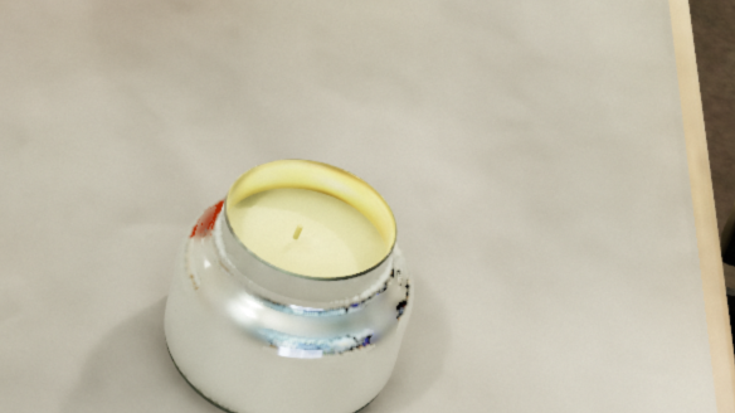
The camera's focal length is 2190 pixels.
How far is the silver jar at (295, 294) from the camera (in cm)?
73.0
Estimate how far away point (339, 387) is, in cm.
72.4
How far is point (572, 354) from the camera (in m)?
0.793
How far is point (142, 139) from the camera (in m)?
0.825
